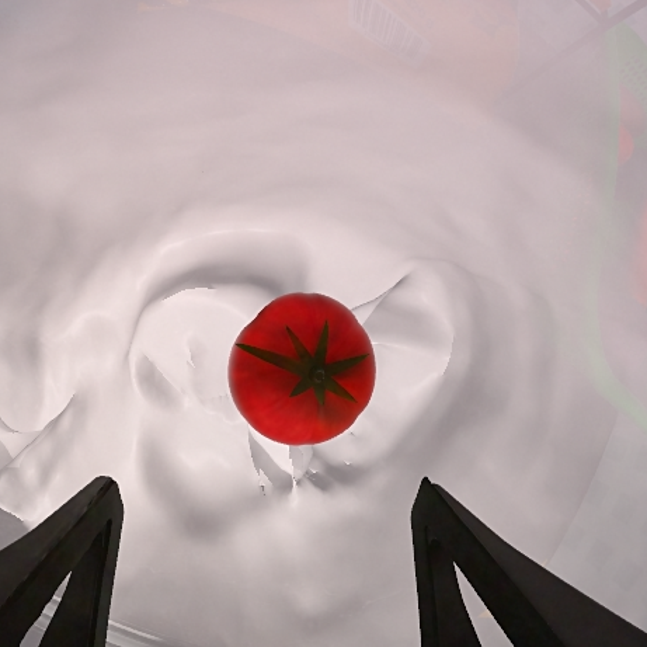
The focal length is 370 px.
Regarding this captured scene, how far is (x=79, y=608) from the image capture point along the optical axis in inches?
2.35

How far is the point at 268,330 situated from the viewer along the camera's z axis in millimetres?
171

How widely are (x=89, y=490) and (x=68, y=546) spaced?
22 mm

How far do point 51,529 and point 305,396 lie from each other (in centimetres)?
12.2

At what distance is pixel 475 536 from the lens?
6.9cm

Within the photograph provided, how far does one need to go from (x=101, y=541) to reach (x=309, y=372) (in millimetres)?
112

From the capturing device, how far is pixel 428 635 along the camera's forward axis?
7.3 centimetres

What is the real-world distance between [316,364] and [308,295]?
0.037 meters

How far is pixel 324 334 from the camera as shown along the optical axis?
0.564 feet

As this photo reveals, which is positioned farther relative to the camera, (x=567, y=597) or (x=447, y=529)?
(x=447, y=529)

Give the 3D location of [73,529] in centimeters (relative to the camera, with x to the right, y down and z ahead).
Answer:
(-5.3, 4.5, 5.9)

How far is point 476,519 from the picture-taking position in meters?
0.077

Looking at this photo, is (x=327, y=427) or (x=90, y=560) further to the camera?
(x=327, y=427)

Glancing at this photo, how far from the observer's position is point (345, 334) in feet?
0.585

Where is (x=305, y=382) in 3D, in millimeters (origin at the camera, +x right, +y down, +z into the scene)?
(-8, 27, 167)

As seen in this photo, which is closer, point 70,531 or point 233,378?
point 70,531

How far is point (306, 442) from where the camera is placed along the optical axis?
180mm
